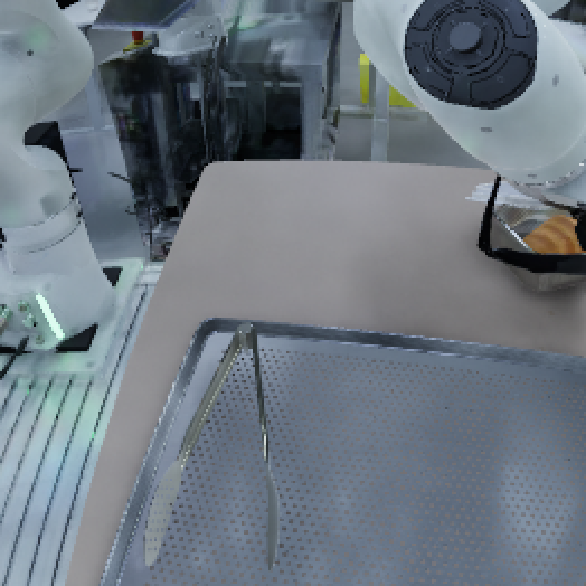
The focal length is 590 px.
> Identify the one closer to the camera: pixel <260, 106> or the metal baking tray at <180, 410>.
metal baking tray at <180, 410>
> How far off is pixel <45, 260> from the metal baking tray at <180, 410> in m? Digits only.
0.33
> Depth to pixel <218, 175>, please. Give it in m. Digits only.
0.84
> Ranking pixel <45, 260> and pixel <233, 59> by distance from the camera, which comes out farther?
pixel <233, 59>
